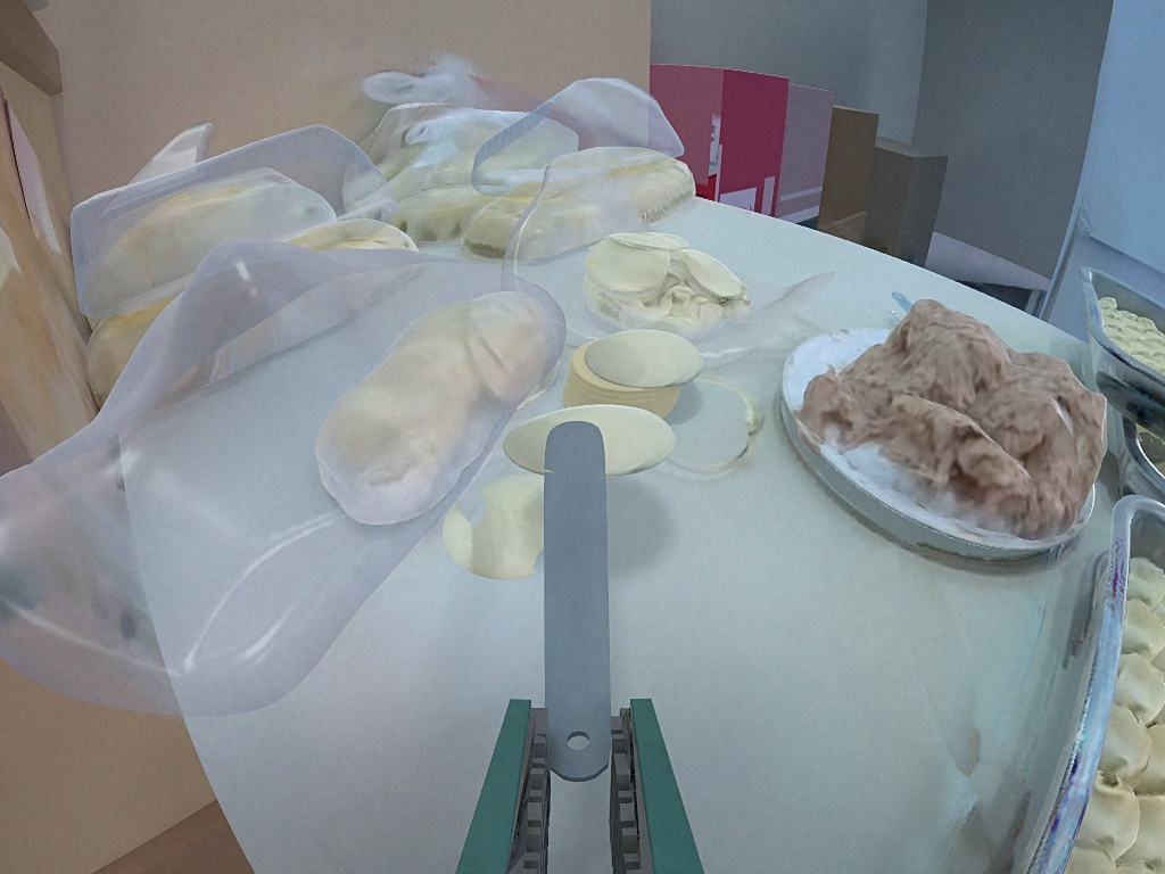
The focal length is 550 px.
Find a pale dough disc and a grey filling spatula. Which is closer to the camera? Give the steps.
Pale dough disc: pixel (624, 433), depth ≈ 23.0 cm
Grey filling spatula: pixel (566, 562), depth ≈ 15.3 cm
Comparison: 15.3 < 23.0
Closer to the camera: grey filling spatula
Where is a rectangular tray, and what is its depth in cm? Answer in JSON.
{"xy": [1080, 747], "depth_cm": 10.3}
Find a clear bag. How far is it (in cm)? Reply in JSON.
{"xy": [216, 466], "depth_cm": 18.8}
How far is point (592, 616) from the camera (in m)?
0.132
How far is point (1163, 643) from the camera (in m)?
0.133
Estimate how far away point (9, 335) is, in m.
0.149
